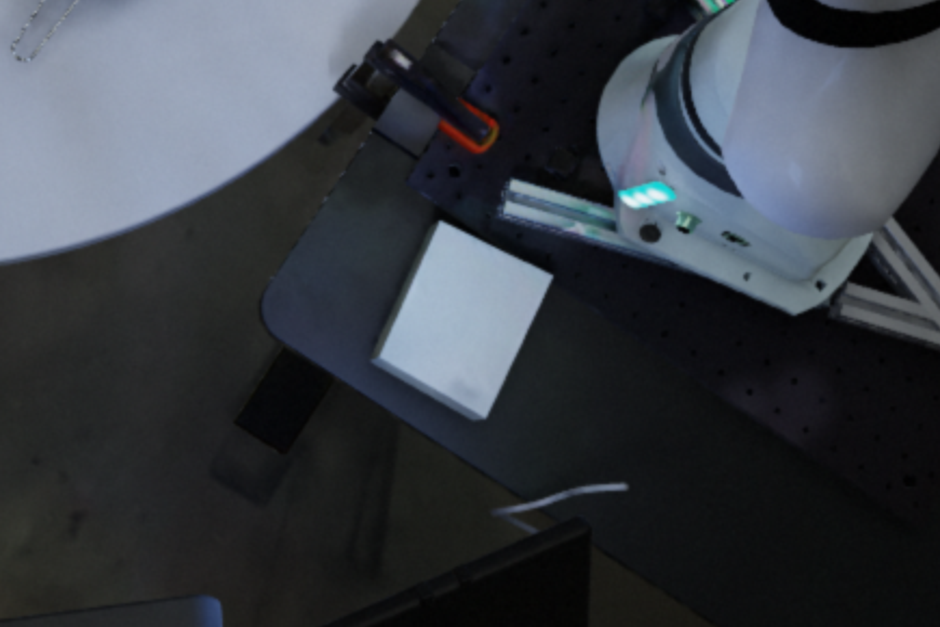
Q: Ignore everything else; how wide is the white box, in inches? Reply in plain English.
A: To fit around the white box, the fingers should spread 3.6 inches.
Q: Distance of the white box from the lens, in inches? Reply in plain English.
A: From the lens, the white box is about 46.5 inches away.
